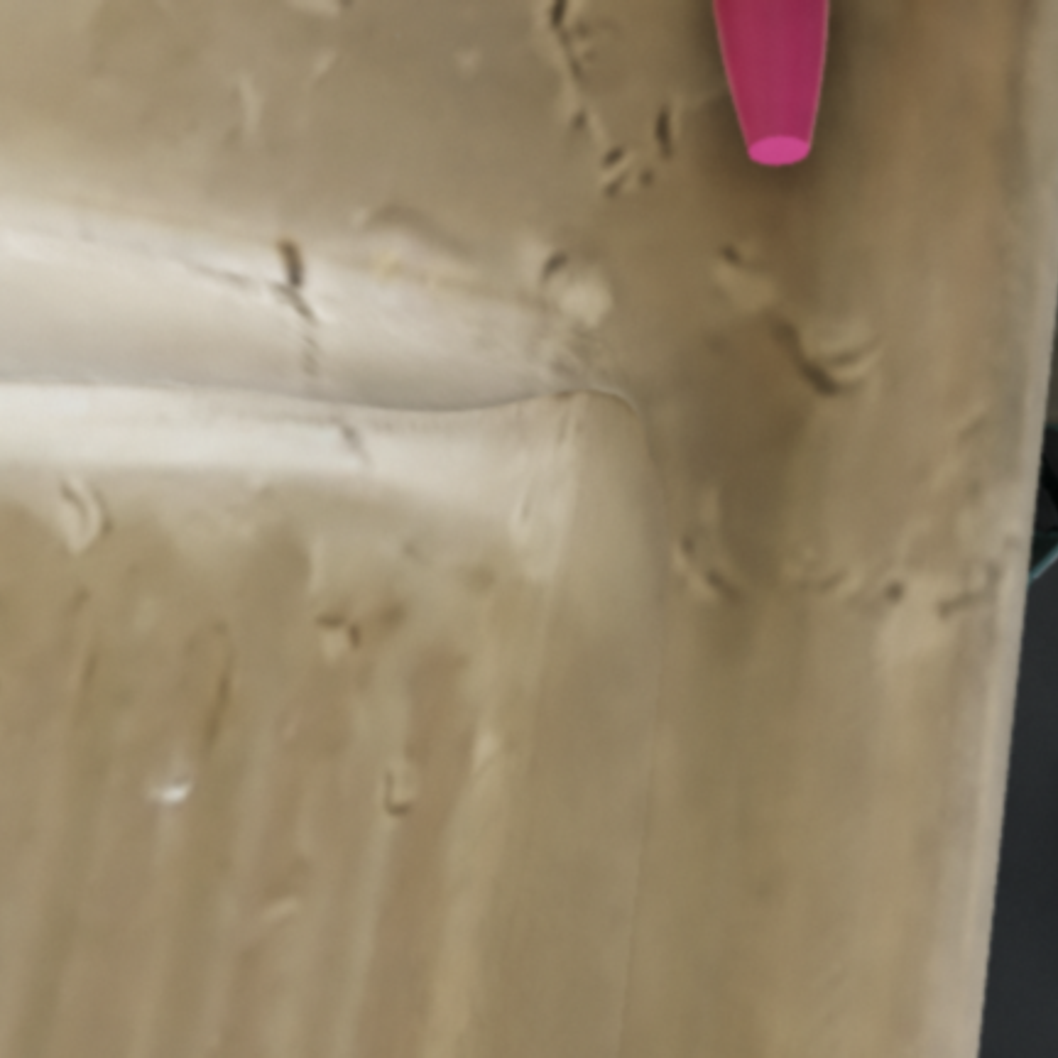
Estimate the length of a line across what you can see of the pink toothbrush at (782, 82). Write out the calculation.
True size: about 1.1 cm
Endpoints: (727, 82), (819, 82)
Apparent size = 819 - 727 = 92 px
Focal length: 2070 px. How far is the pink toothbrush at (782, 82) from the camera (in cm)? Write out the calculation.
Distance = focal length * true size / apparent size = 2070 * 1.1 / 92 = 24.8 cm
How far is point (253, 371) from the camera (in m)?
0.28
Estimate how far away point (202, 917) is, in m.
0.27
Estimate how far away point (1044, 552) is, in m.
1.05
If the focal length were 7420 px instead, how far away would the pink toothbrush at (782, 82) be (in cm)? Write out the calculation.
Distance = focal length * true size / apparent size = 7420 * 1.1 / 92 = 88.7 cm
